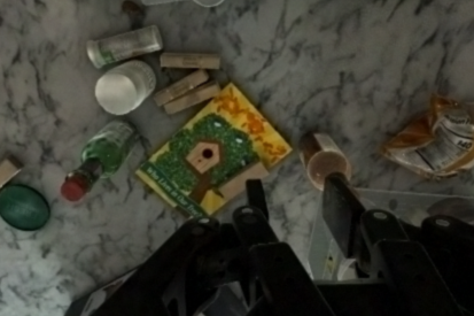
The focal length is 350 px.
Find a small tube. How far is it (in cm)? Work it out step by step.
Pixel: (113, 45)
Endpoints: (102, 52), (160, 36)
Span in pixels = sqrt((160 - 102)^2 + (52 - 36)^2) = 60 px
Real span: about 7.4 cm
Depth = focal length * real span / span in pixels = 350 * 7.4 / 60 = 43.2 cm
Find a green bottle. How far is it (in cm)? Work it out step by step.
Pixel: (102, 163)
Endpoints: (88, 142), (120, 167)
Span in pixels = sqrt((120 - 88)^2 + (167 - 142)^2) = 41 px
Real span: about 4.6 cm
Depth = focal length * real span / span in pixels = 350 * 4.6 / 41 = 39.3 cm
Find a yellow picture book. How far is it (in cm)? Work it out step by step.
Pixel: (184, 174)
Endpoints: (168, 202), (262, 114)
Span in pixels = sqrt((262 - 168)^2 + (202 - 114)^2) = 129 px
Real span: about 19.4 cm
Depth = focal length * real span / span in pixels = 350 * 19.4 / 129 = 52.6 cm
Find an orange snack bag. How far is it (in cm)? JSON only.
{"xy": [427, 144], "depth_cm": 44.4}
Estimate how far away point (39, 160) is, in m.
0.524
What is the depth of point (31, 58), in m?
0.462
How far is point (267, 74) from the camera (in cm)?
45.8
